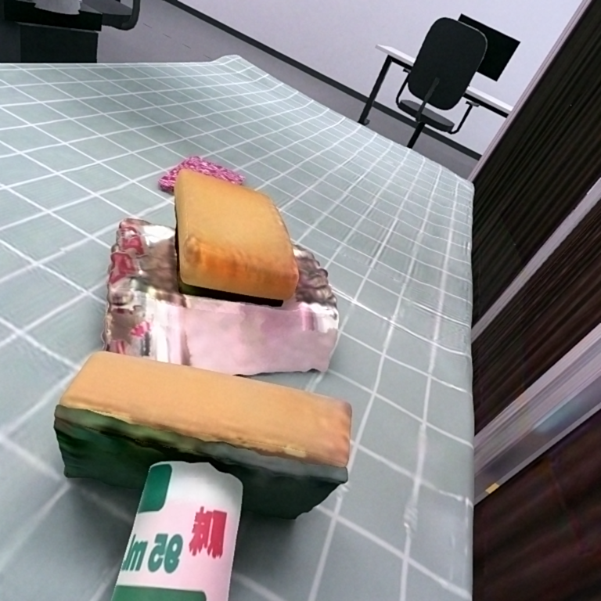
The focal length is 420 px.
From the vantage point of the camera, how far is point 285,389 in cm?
16.7

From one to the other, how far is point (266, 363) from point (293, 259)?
0.068 m

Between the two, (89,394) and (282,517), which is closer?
(89,394)

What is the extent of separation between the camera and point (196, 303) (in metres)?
0.242

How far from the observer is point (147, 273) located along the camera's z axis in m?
0.239

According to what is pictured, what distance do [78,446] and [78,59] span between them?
0.781 metres

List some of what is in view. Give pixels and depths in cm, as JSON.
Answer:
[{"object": "yellow sponge", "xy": [231, 232], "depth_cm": 25.5}]

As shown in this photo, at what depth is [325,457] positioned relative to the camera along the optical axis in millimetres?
156

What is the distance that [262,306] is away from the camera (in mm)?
267

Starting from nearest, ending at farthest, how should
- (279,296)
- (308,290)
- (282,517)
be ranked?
(282,517)
(279,296)
(308,290)

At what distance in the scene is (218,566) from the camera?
0.459 feet

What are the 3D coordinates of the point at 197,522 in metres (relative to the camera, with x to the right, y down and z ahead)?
(-0.035, 0.075, 0.142)

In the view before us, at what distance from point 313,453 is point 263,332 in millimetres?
113

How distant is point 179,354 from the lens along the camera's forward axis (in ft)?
0.778

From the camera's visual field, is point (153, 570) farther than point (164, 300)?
No

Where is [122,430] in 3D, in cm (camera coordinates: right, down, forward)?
(-6.0, 4.3, 14.0)

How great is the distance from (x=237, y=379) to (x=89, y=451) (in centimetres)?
5.9

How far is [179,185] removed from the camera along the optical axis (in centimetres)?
27.7
